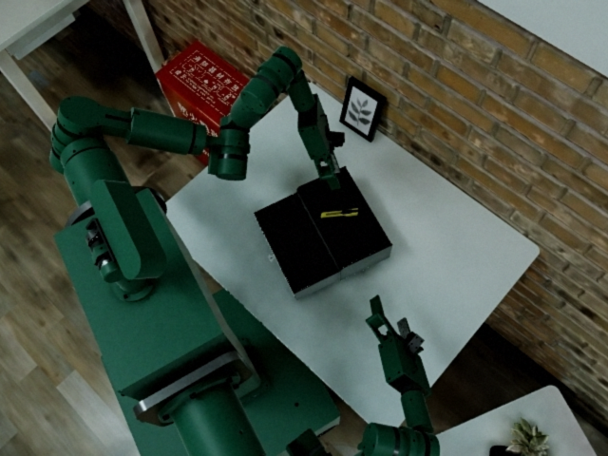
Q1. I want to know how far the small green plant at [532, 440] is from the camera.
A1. roughly 1.44m

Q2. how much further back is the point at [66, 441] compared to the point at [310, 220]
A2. roughly 0.54m

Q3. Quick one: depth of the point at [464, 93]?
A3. roughly 1.18m

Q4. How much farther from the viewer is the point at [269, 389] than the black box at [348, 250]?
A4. roughly 0.37m

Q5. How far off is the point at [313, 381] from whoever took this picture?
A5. roughly 1.69m

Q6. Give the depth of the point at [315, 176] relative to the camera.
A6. roughly 1.49m

